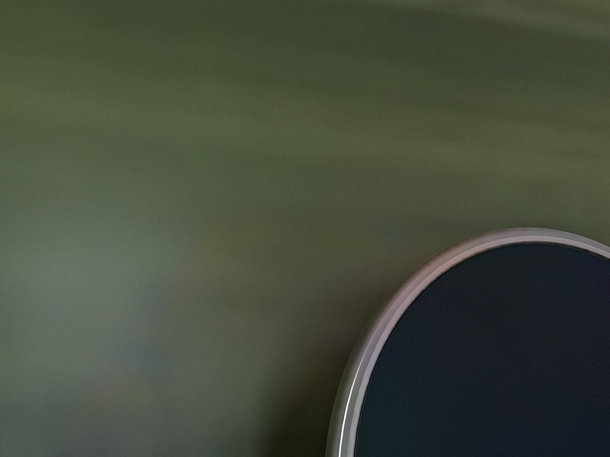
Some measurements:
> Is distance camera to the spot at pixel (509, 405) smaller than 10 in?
yes
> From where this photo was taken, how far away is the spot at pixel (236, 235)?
19.2 cm from the camera.
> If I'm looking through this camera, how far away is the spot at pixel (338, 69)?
Roughly 22.1 cm.
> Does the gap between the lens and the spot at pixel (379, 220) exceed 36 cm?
no
